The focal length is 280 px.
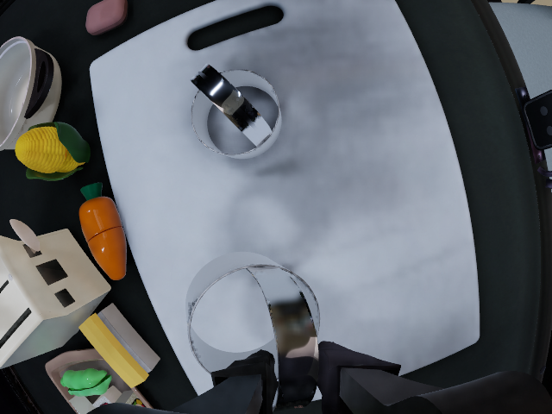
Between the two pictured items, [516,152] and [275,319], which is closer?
[275,319]

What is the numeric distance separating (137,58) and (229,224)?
0.16 metres

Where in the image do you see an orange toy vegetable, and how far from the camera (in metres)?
(102, 222), 0.190 metres

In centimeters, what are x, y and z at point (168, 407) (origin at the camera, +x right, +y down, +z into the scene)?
(-11.7, 21.8, 24.0)

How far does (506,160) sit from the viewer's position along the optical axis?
0.636 feet

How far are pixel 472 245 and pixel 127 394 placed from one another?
363 millimetres

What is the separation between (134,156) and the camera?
20.5 centimetres

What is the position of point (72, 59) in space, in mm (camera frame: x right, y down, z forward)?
(-207, -150, 209)

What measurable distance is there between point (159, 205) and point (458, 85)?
26.4 centimetres

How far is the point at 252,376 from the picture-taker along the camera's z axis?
65 mm

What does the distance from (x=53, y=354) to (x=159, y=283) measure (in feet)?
0.75

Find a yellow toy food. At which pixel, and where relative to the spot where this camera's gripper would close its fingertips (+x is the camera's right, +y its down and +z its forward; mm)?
[53, 144], offset (-172, -103, 69)

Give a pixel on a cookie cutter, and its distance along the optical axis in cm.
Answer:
(282, 285), 10.3 cm

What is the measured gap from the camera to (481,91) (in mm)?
190

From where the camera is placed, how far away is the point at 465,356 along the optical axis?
8.43 inches

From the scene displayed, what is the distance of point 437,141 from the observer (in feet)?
0.62

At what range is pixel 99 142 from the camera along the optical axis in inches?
8.48

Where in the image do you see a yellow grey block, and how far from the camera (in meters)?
(114,324), 0.212 meters

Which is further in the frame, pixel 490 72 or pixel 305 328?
pixel 490 72

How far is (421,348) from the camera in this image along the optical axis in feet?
0.68

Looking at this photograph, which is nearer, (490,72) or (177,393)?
(490,72)
